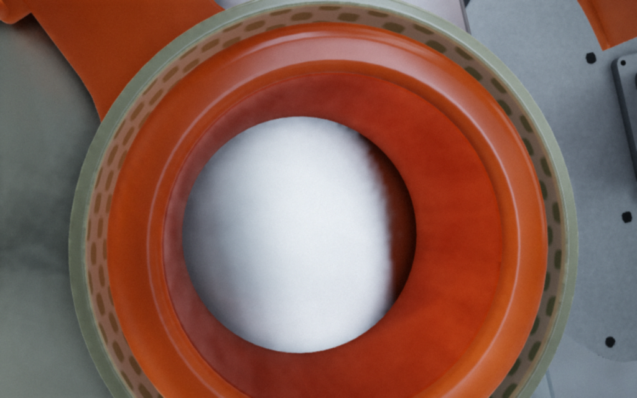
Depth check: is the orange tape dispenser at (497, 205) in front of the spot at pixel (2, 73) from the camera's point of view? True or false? True
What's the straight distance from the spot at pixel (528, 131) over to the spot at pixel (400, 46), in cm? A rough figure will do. About 3 cm, straight-line.
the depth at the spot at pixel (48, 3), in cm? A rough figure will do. Its depth is about 13 cm.
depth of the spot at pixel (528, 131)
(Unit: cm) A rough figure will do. Close to 11 cm.
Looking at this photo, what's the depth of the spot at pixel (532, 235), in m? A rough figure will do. It's 0.10 m away.
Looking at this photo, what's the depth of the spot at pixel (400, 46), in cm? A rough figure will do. The spot at pixel (400, 46) sits about 10 cm away.
